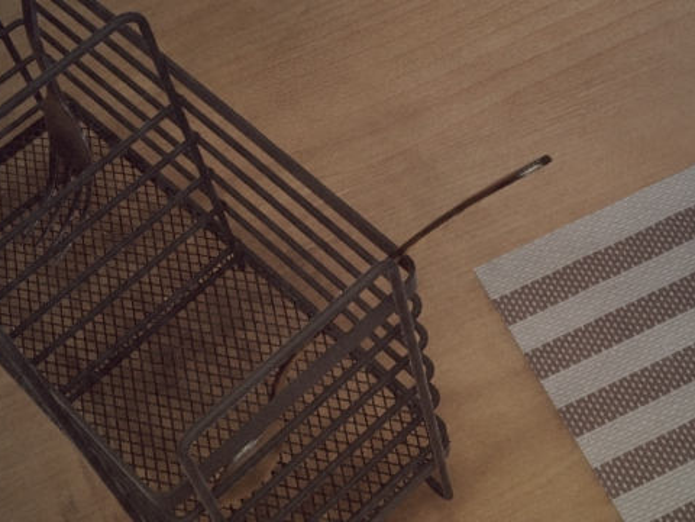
Between the metal fork @ 73,147 and the long handled utensil @ 396,257, the object deeper in the scene is the metal fork.
The camera depth at the black wire utensil basket @ 132,496 is 35.0 centimeters.
Judging by eye, the spot at pixel 78,280 is 38.9 centimeters from the camera.
A straight line from the long handled utensil @ 396,257 to the spot at pixel 372,237 would be 2.0 centimeters long.
Measured point to point, the black wire utensil basket @ 132,496 and the metal fork @ 73,147 are 13.3 centimeters apart.
Of the spot at pixel 372,237 and the spot at pixel 508,405, the shallower in depth is the spot at pixel 372,237.
